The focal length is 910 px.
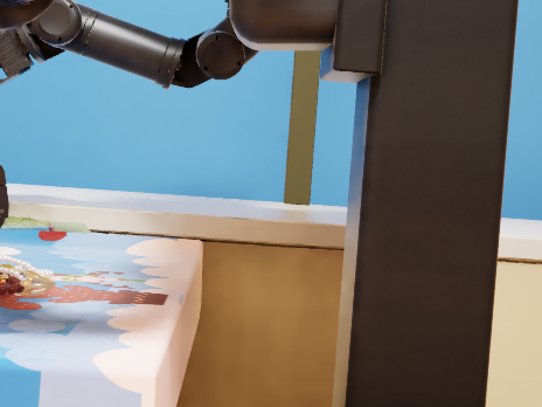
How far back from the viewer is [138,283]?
4.118 ft

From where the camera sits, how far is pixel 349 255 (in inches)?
47.28

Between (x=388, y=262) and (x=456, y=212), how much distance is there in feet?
0.34

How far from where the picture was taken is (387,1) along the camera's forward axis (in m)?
1.11

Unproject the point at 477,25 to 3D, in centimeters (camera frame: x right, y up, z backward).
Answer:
(25.6, 22.1, -111.4)

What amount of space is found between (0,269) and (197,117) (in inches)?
39.42

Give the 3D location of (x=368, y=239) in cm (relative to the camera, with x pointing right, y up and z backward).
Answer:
(12.1, -4.4, -112.7)

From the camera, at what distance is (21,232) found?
5.347 feet

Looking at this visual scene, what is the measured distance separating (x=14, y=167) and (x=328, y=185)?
2.395 ft

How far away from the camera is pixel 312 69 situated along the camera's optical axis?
2083 mm

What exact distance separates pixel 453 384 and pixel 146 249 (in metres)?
0.65

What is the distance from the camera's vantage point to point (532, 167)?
2.15m

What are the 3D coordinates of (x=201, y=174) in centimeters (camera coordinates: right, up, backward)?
(-16.2, 6.7, -213.4)

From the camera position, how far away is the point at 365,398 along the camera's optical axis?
1.14 metres

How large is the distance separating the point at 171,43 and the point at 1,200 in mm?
532

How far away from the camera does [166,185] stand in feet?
7.00

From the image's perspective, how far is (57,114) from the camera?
211.5 cm
